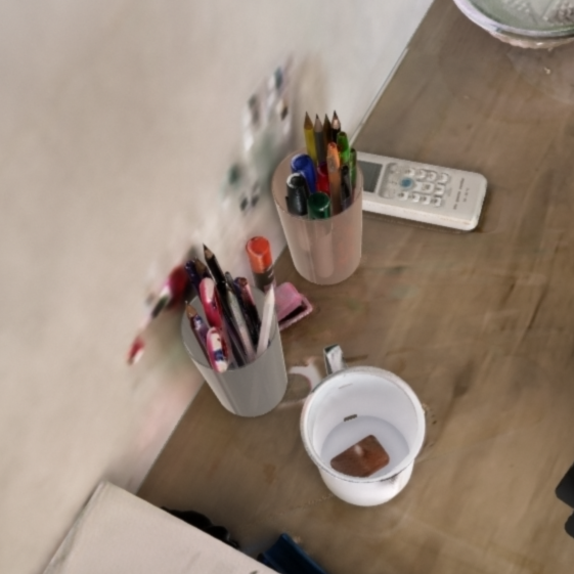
1. Does the clear pen cup at (334, 263) fall at a range of less than 310 mm from the camera?
no
2. Distance of the white mug at (381, 399) from camera < 1000 mm?
yes
3. Could you estimate how far the spot at (563, 424) is from the camera in mm? Digits only.
687
4. Which is farther out, the spot at (451, 99) or the spot at (568, 319)?
spot at (451, 99)
5. What's the length of the vector from the clear pen cup at (334, 263) to the white mug at (381, 399) in mm? Digits only.
133
6. is the spot at (557, 505) closer than 380 mm to the camera
no
7. What distance is the spot at (515, 402) from the camera at in mm? Digits only.
699
8. distance from camera to the spot at (549, 292) in mm? Digits only.
742
